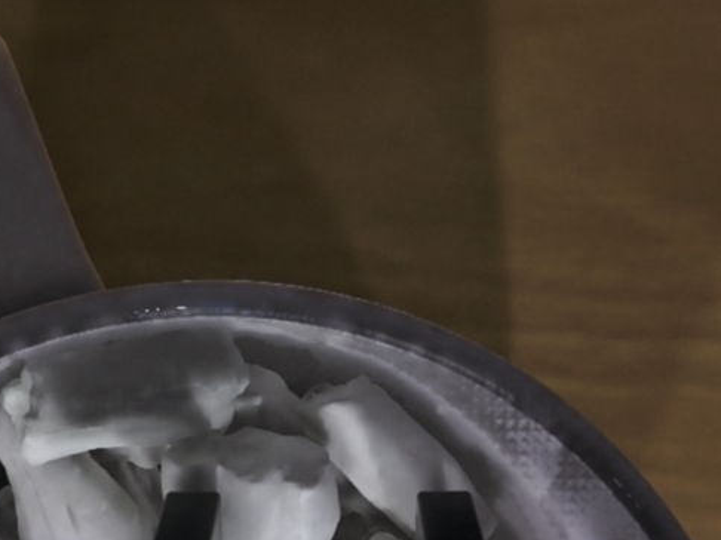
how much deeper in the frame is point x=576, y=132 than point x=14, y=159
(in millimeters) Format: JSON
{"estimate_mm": 91}
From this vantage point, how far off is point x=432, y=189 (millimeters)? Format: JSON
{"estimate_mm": 234}
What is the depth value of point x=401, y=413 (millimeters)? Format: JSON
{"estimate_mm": 194}
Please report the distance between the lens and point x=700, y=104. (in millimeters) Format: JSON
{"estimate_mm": 242}
